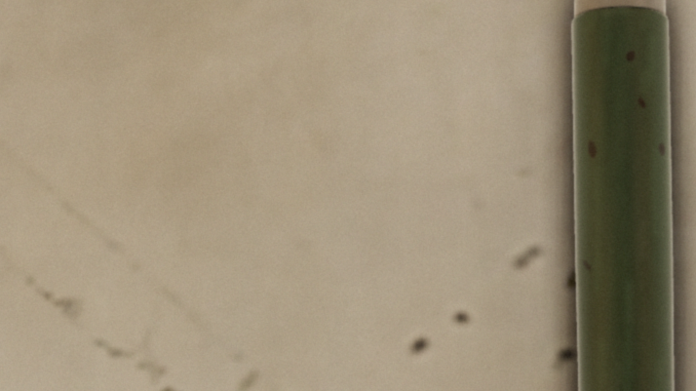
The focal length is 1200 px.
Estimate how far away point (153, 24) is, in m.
0.173
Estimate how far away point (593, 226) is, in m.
0.145
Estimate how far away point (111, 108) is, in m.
0.172
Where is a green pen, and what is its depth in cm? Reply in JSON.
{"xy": [630, 28], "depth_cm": 14.6}
